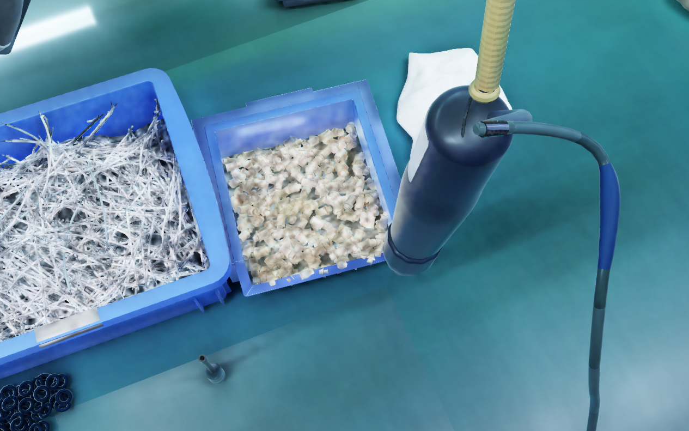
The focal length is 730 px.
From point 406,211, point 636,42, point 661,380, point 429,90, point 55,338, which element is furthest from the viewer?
point 636,42

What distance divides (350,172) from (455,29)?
0.18 metres

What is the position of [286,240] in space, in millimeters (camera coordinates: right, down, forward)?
(-42, 18, 534)

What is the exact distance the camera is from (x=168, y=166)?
0.56 m

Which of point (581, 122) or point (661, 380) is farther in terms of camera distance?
point (581, 122)

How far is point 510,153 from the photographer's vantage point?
60.0 cm

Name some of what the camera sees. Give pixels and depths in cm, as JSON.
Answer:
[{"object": "cable", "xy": [497, 119], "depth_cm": 25.3}, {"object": "small blue bin", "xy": [300, 107], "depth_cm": 55.3}]

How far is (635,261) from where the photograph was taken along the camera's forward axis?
1.842 feet

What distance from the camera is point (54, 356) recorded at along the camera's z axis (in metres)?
0.53

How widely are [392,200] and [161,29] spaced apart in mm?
286

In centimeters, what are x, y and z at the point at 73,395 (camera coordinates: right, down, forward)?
(-19.6, 13.0, 52.4)

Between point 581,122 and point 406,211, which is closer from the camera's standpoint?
point 406,211

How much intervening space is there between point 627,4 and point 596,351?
0.47 metres

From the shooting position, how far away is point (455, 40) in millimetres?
646

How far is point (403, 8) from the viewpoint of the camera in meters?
0.66

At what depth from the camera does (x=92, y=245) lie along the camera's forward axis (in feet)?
1.74

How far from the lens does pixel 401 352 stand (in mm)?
535

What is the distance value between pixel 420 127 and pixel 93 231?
0.27m
